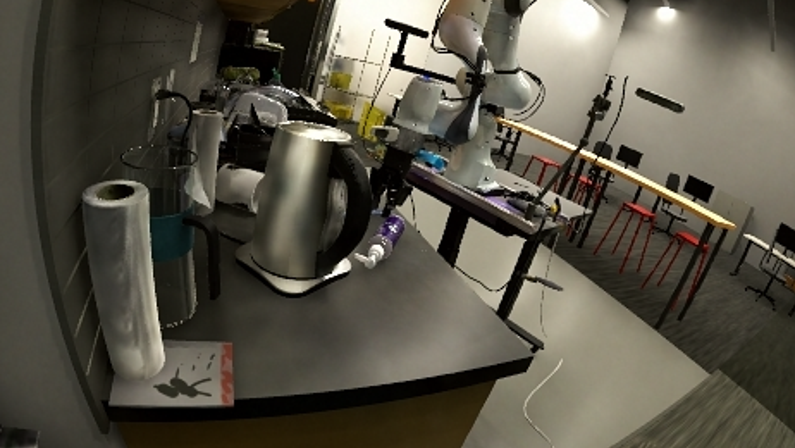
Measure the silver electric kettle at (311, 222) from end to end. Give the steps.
Physical size ~ 23.7 cm
Edge pixels: (300, 280), (330, 127)
Apparent size = sqrt((330 - 300)**2 + (280 - 127)**2) = 156 px
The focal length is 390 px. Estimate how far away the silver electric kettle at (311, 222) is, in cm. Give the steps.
Distance from the camera = focal length * physical size / apparent size = 390 * 23.7 / 156 = 59.2 cm
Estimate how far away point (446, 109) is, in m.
0.926
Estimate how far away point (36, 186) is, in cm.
17.2
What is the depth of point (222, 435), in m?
0.400
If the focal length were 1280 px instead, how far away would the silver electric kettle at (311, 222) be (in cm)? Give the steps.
Distance from the camera = focal length * physical size / apparent size = 1280 * 23.7 / 156 = 194.5 cm
